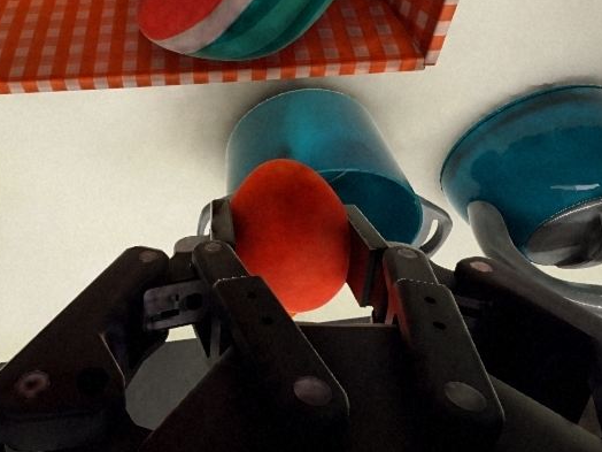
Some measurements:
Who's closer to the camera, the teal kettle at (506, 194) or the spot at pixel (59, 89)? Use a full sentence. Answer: Of the two, the teal kettle at (506, 194) and the spot at pixel (59, 89), the one nearest the camera is the spot at pixel (59, 89).
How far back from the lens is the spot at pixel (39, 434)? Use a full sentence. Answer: Looking through the camera, the spot at pixel (39, 434) is about 6.9 cm away.
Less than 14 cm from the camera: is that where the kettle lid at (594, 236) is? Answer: no
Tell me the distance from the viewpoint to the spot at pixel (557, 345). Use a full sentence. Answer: The picture puts the spot at pixel (557, 345) at a depth of 11.8 cm.
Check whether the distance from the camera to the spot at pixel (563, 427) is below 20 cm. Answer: yes
